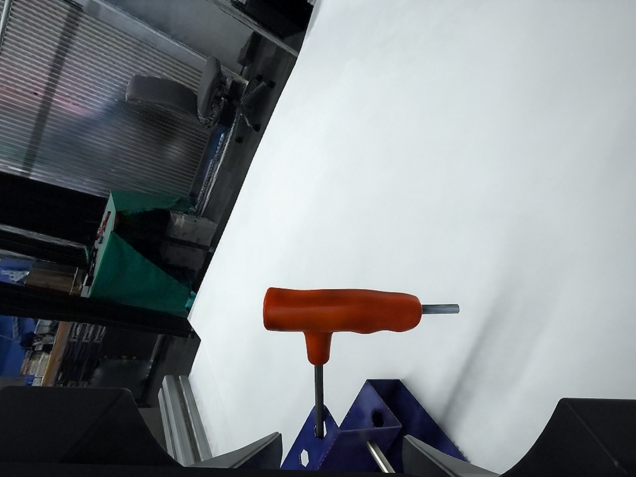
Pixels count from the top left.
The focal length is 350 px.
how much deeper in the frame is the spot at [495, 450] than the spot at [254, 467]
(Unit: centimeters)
8.5 centimetres
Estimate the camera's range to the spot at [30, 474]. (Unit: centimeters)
3.7 centimetres
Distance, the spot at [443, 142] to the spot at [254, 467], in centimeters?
25.1 centimetres
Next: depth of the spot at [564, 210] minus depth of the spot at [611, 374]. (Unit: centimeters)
3.3 centimetres
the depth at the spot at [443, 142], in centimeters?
27.2 centimetres
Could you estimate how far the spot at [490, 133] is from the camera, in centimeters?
24.0 centimetres
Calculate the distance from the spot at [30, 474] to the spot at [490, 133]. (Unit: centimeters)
27.1 centimetres
